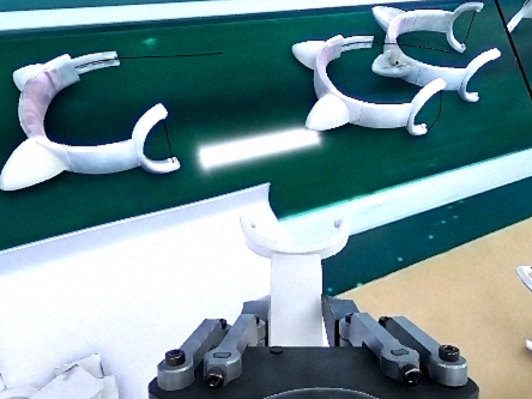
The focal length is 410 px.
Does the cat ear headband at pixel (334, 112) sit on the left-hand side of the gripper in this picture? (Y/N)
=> N
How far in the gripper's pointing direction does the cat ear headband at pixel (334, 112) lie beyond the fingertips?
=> 9.6 in
